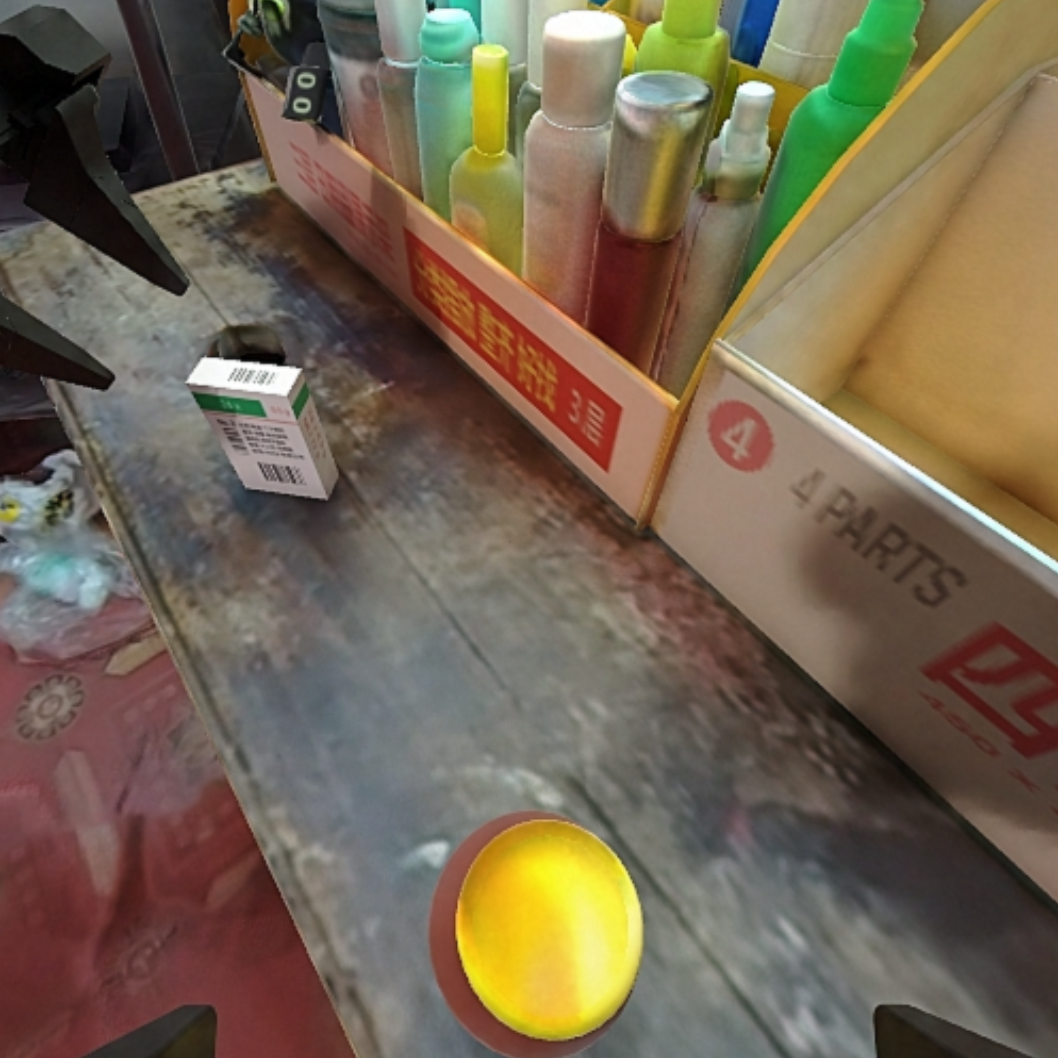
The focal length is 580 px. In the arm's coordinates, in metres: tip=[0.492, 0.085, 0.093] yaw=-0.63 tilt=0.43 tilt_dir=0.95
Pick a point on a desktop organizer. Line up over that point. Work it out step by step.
Desktop organizer: at (507, 335)
Going straight down, the gripper lands at: (535, 1026)
Error right in the image ≈ 0.000 m
Error up in the image ≈ 0.311 m
Image right, in the arm's axes = (cos(yaw), sin(yaw)) = (cos(-0.63), sin(-0.63)) = (0.808, -0.589)
Image up, in the arm's axes = (-sin(yaw), cos(yaw)) = (0.589, 0.808)
Move = error right * image right + error up * image up = 0.000 * (0.808, -0.589) + 0.311 * (0.589, 0.808) = (0.183, 0.251) m
New position = tip + move = (0.492, 0.085) + (0.183, 0.251) = (0.675, 0.336) m
Length of the move = sqrt(0.183^2 + 0.251^2) = 0.311 m
Already lined up (within 0.02 m)? 0.311 >= 0.02, so no
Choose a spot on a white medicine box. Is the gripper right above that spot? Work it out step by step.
White medicine box: at (271, 411)
Going straight down, the gripper lands at: (535, 1026)
Error right in the image ≈ -0.119 m
Error up in the image ≈ 0.231 m
Image right, in the arm's axes = (cos(yaw), sin(yaw)) = (cos(-0.63), sin(-0.63)) = (0.808, -0.589)
Image up, in the arm's axes = (-sin(yaw), cos(yaw)) = (0.589, 0.808)
Move = error right * image right + error up * image up = -0.119 * (0.808, -0.589) + 0.231 * (0.589, 0.808) = (0.040, 0.257) m
New position = tip + move = (0.492, 0.085) + (0.040, 0.257) = (0.532, 0.342) m
Length of the move = sqrt(0.040^2 + 0.257^2) = 0.260 m
Lined up (within 0.02 m)? 0.260 >= 0.02, so no
